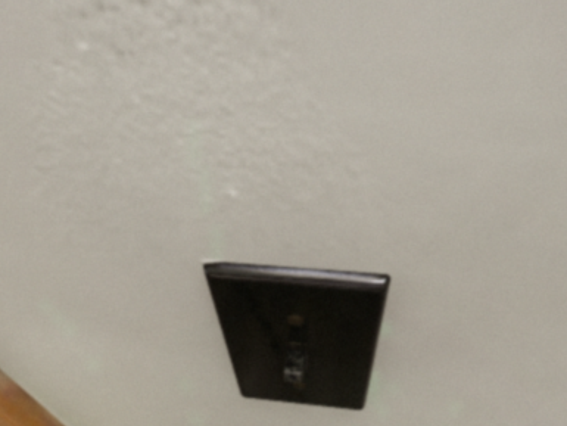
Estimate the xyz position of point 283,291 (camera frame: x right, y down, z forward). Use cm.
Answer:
(0.0, 3.0, 15.3)

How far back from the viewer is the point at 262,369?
20.1 centimetres

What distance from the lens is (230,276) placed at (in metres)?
0.153

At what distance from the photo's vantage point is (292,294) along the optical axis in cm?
15.4

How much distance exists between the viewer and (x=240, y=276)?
0.152 meters

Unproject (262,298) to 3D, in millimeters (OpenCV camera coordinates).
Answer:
(-8, 33, 159)

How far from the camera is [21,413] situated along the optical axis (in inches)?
11.15

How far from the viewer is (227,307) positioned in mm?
167

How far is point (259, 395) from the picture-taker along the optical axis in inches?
8.84

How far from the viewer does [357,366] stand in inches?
7.34

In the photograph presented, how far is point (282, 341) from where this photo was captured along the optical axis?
18.0 centimetres

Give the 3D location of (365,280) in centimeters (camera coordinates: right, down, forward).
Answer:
(2.9, 2.5, 14.6)
